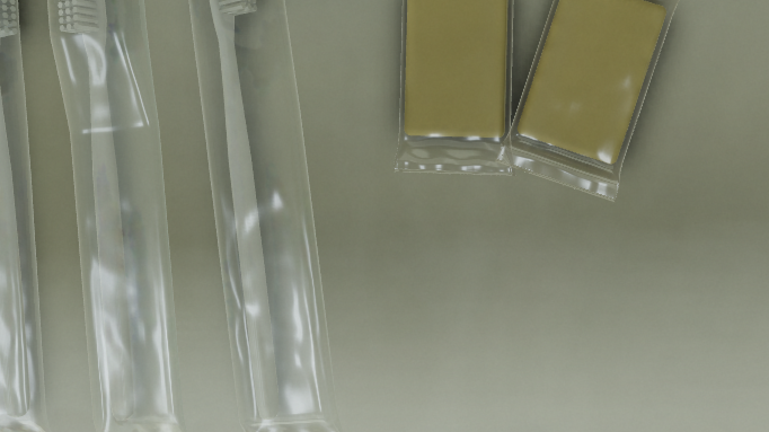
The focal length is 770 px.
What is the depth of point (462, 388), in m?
0.260
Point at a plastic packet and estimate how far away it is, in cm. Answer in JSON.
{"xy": [571, 88], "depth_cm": 24.5}
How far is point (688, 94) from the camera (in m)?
0.248
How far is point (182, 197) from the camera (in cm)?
28.0
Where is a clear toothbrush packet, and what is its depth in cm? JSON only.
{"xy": [255, 281], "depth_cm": 26.1}
